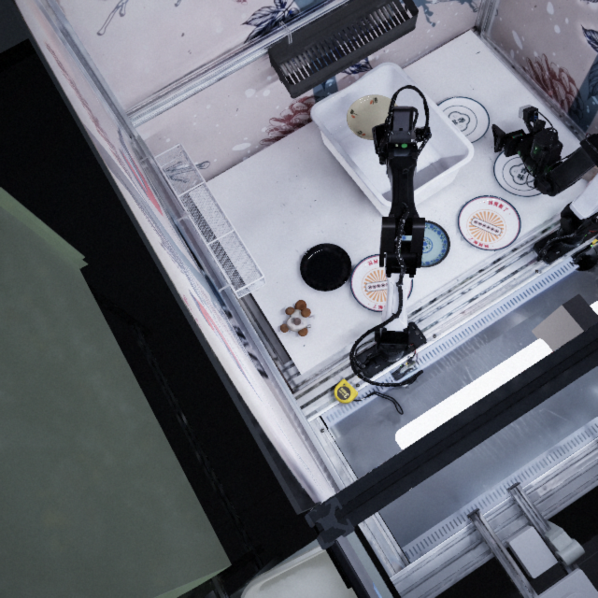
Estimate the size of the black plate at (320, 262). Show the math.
Real size ≈ 15.3 cm
Opposite edges: (300, 267), (352, 267)
Size in the image = 352 − 300 = 52 px
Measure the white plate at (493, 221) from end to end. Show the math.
Real size ≈ 17.9 cm
Opposite edges: (457, 223), (521, 223)
Size in the image = 521 − 457 = 64 px
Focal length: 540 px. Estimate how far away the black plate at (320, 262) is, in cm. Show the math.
Depth = focal length × real size ÷ size in the image = 540 × 15.3 ÷ 52 = 158.9 cm
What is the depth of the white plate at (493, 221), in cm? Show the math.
Depth = focal length × real size ÷ size in the image = 540 × 17.9 ÷ 64 = 151.0 cm
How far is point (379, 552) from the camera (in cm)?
135.4
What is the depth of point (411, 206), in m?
1.16
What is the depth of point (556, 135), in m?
1.39
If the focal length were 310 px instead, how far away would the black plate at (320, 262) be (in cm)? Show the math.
Depth = focal length × real size ÷ size in the image = 310 × 15.3 ÷ 52 = 91.2 cm
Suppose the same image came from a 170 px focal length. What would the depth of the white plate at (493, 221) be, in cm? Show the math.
Depth = focal length × real size ÷ size in the image = 170 × 17.9 ÷ 64 = 47.5 cm
